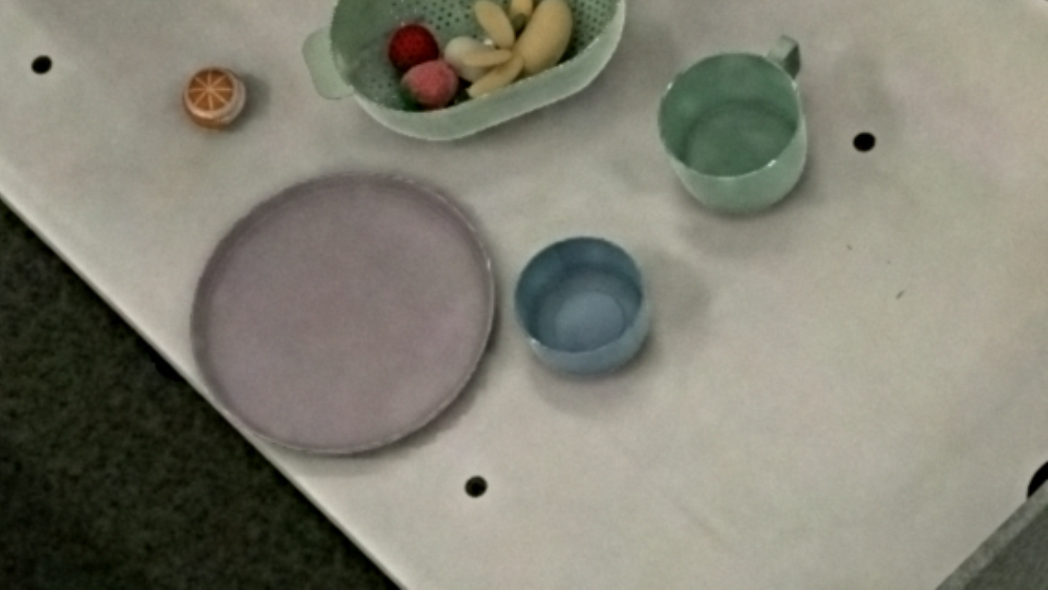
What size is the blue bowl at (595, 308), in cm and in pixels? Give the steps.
Actual size ≈ 12.0 cm
Edges: (553, 243), (615, 368)
Apparent size = sqrt((615 - 553)^2 + (368 - 243)^2) = 140 px
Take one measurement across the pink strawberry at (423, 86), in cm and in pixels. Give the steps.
Actual size ≈ 5.0 cm
Edges: (399, 86), (456, 86)
Apparent size = 456 - 399 = 57 px
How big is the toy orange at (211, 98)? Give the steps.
Actual size ≈ 5.5 cm
Edges: (191, 119), (235, 75)
Apparent size = sqrt((235 - 191)^2 + (119 - 75)^2) = 62 px
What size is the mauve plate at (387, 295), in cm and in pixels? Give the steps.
Actual size ≈ 26.9 cm
Edges: (234, 421), (451, 203)
Apparent size = sqrt((451 - 234)^2 + (421 - 203)^2) = 308 px
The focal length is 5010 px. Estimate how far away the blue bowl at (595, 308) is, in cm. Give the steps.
Distance from the camera = focal length * actual size / apparent size = 5010 * 12.0 / 140 = 429.4 cm
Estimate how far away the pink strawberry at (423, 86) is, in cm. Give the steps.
Distance from the camera = focal length * actual size / apparent size = 5010 * 5.0 / 57 = 439.5 cm
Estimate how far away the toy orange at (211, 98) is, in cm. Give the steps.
Distance from the camera = focal length * actual size / apparent size = 5010 * 5.5 / 62 = 444.4 cm
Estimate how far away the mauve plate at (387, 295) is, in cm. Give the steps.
Distance from the camera = focal length * actual size / apparent size = 5010 * 26.9 / 308 = 437.6 cm
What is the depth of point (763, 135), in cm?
436.5
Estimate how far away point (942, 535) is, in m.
4.140
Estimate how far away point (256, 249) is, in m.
4.411
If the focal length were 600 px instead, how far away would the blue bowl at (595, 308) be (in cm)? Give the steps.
Distance from the camera = focal length * actual size / apparent size = 600 * 12.0 / 140 = 51.4 cm
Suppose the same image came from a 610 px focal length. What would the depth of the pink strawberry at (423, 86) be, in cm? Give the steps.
Distance from the camera = focal length * actual size / apparent size = 610 * 5.0 / 57 = 53.5 cm
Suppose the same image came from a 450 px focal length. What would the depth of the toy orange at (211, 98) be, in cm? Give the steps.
Distance from the camera = focal length * actual size / apparent size = 450 * 5.5 / 62 = 39.9 cm
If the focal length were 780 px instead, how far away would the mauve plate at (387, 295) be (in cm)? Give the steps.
Distance from the camera = focal length * actual size / apparent size = 780 * 26.9 / 308 = 68.1 cm
